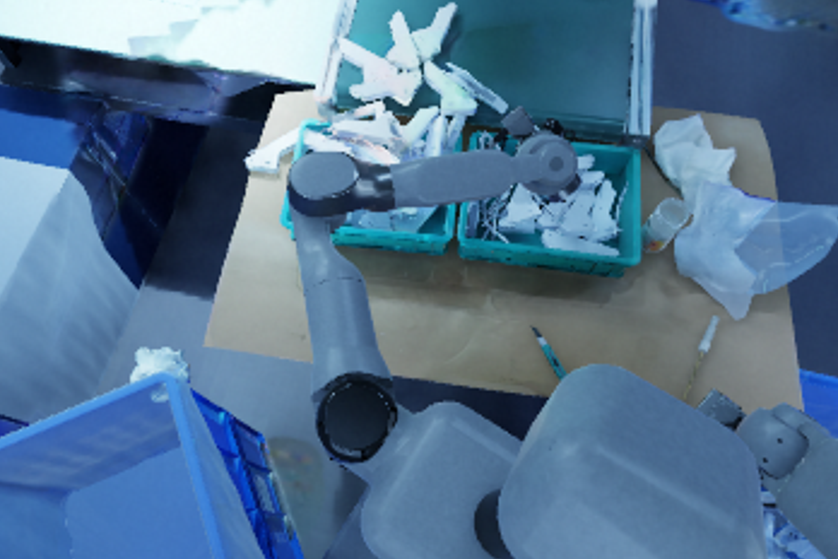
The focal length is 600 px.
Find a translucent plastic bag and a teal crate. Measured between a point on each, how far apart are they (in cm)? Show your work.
Translucent plastic bag: at (766, 259), depth ≈ 113.6 cm
Teal crate: at (429, 242), depth ≈ 117.4 cm
Offset in the image plane ≈ 63.5 cm
Depth offset = 117.4 - 113.6 = 3.8 cm
Straight-line distance = √(offset in the image plane² + depth offset²) = √(63.5² + 3.8²) = 63.6 cm
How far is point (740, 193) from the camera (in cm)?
112.3
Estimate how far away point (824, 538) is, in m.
0.557
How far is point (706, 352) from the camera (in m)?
1.109
